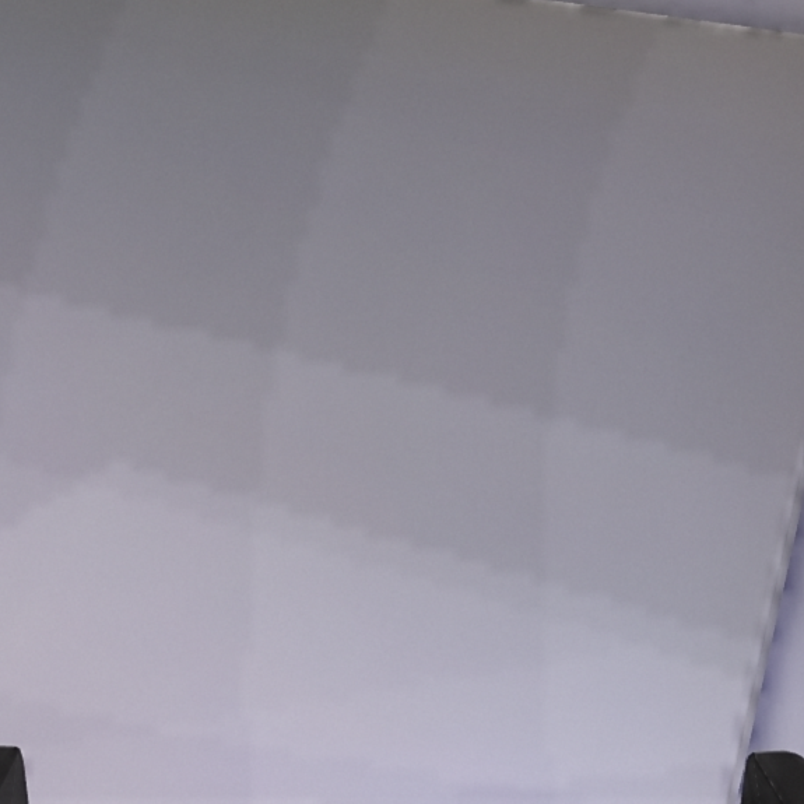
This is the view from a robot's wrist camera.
<question>from the fingertips, is pixel [554, 645] under 200 mm away</question>
<answer>Yes.</answer>
